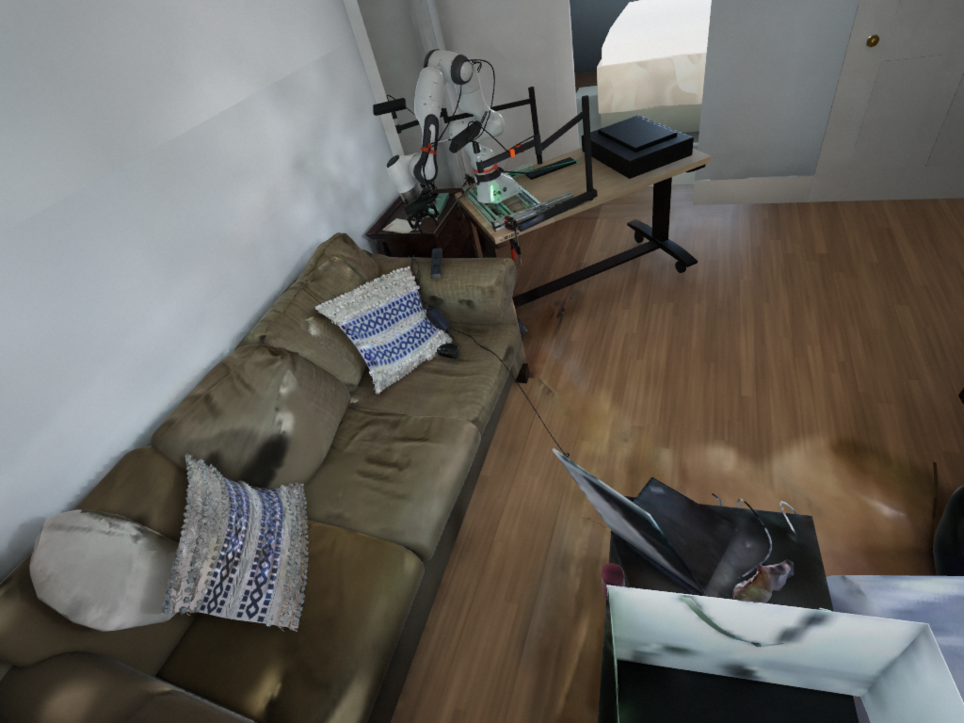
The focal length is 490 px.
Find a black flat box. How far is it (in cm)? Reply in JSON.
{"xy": [641, 129], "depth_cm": 254.5}
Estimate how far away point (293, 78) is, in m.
2.162
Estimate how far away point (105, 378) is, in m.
1.568
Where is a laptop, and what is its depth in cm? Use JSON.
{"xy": [677, 534], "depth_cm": 141.3}
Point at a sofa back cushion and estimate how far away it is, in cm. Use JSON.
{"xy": [257, 400], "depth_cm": 173.5}
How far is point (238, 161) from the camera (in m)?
1.945
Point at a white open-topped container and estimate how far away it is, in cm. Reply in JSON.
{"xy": [845, 638], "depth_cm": 89.3}
